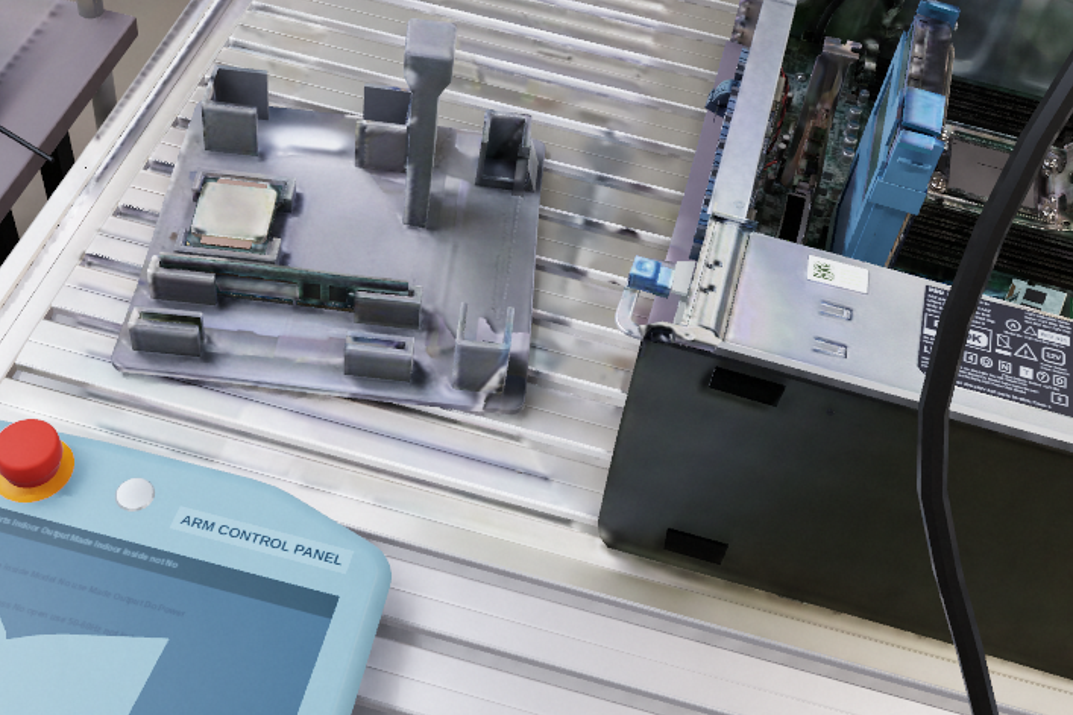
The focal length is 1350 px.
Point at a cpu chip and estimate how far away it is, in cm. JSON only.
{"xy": [217, 225], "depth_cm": 76.1}
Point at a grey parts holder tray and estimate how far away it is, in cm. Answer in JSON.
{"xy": [445, 199], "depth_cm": 81.1}
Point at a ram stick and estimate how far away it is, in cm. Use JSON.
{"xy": [298, 289], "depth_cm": 73.1}
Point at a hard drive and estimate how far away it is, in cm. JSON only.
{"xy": [906, 155], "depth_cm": 61.2}
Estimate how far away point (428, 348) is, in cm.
73.4
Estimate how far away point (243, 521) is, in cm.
62.5
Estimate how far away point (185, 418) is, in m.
0.702
